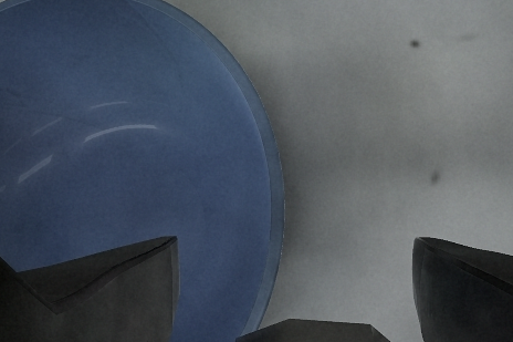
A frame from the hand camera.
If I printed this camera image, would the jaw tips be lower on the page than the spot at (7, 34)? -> yes
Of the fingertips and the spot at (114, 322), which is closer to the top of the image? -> the fingertips
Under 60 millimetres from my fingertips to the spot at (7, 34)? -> no
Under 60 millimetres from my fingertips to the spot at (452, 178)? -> no
